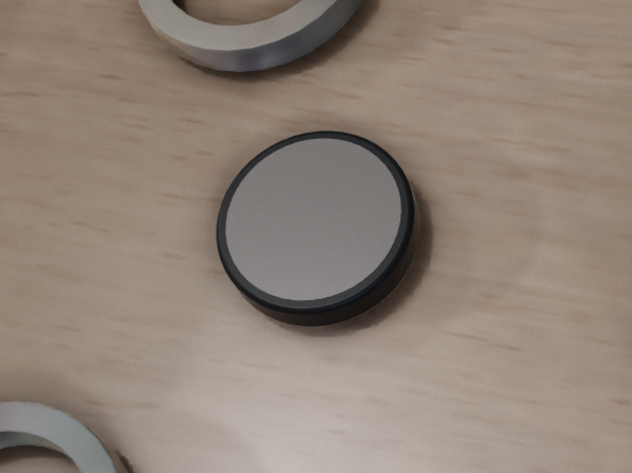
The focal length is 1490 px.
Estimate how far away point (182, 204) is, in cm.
38.6
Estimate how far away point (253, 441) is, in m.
0.355
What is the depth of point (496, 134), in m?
0.373
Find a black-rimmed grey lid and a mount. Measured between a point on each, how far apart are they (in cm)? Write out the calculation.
Black-rimmed grey lid: pixel (304, 213), depth: about 36.2 cm
Mount: pixel (260, 49), depth: about 38.5 cm
Gap in the image plane: about 4.5 cm
Depth gap = 38.5 - 36.2 = 2.3 cm
Total distance = sqrt(gap in the image plane^2 + depth gap^2) = sqrt(4.5^2 + 2.3^2) = 5.1 cm
